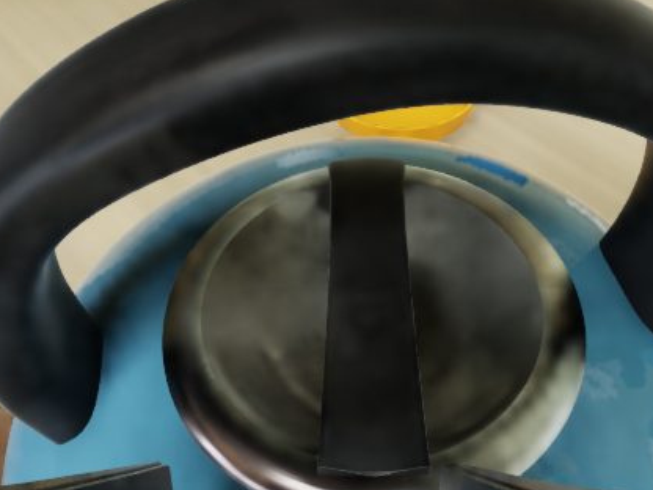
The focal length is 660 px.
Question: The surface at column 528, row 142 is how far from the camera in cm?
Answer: Approximately 34.5 cm.

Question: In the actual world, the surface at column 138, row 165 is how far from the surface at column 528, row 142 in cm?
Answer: Approximately 29.0 cm.

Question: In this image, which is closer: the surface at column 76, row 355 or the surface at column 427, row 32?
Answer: The surface at column 427, row 32.

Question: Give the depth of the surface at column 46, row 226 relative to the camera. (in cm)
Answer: Approximately 9.9 cm.

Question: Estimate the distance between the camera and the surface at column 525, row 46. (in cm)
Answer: Approximately 8.8 cm.

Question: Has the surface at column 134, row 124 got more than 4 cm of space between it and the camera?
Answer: Yes.

